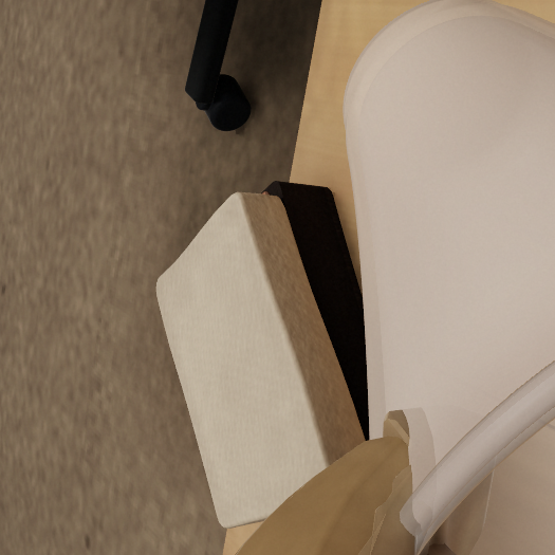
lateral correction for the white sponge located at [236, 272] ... Left.
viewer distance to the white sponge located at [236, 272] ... 300 millimetres.
